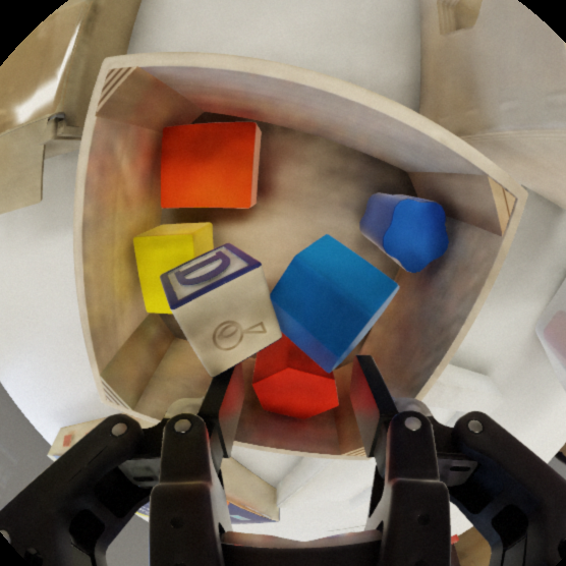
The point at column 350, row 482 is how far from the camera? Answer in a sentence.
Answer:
I'd estimate 199 mm.
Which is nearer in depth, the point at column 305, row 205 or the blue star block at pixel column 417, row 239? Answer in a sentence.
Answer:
The blue star block at pixel column 417, row 239 is in front.
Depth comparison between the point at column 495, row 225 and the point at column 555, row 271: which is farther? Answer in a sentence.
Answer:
The point at column 555, row 271 is further.
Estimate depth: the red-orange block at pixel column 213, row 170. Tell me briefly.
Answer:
Maybe 90 mm.
